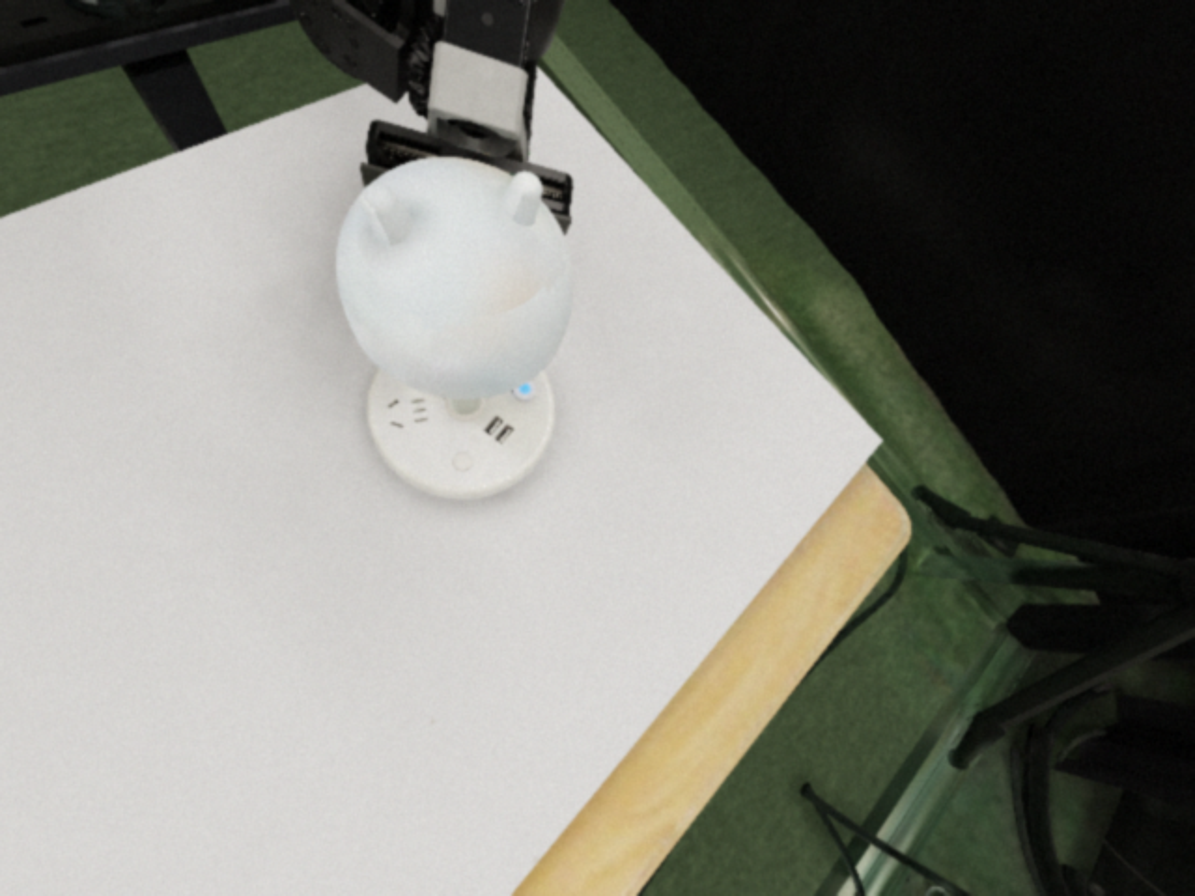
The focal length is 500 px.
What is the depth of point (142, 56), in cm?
35.6
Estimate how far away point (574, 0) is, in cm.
135.6
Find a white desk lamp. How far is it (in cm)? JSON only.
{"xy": [439, 294], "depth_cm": 16.2}
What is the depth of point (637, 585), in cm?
34.2
